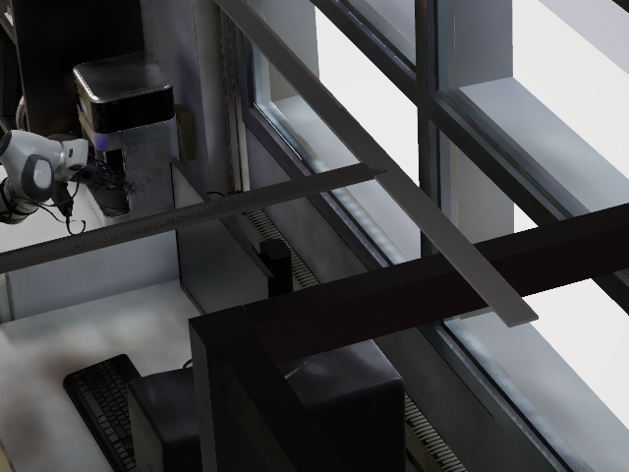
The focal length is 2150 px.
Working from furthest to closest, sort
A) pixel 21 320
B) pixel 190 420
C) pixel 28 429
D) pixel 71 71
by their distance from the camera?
pixel 71 71
pixel 21 320
pixel 28 429
pixel 190 420

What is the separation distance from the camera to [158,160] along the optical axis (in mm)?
5023

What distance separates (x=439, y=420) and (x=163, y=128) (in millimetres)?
1091

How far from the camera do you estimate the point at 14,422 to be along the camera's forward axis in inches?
184.58

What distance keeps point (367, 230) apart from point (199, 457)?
831 mm

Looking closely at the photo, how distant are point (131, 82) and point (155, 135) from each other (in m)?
0.136

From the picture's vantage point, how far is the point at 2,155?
15.842 feet

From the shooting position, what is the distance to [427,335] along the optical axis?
13.957 ft

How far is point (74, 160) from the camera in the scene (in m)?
4.869

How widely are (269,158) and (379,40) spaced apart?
90.2 cm

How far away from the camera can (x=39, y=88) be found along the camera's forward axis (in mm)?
5344

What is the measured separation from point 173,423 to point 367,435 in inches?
14.68

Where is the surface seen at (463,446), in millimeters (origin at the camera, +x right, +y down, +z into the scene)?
(293, 415, 4229)

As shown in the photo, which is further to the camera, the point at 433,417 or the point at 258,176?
the point at 258,176

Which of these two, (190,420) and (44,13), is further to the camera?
(44,13)

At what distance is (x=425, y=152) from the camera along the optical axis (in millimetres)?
4010

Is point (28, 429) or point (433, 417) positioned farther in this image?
point (28, 429)

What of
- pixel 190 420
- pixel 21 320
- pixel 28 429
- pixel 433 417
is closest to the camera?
pixel 190 420

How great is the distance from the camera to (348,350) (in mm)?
4012

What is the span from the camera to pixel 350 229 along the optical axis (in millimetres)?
4526

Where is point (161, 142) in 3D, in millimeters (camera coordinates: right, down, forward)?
(-356, -219, 5001)

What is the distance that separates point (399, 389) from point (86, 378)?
1.070 metres

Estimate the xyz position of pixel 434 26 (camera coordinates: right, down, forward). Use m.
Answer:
(0.216, -0.377, 3.855)
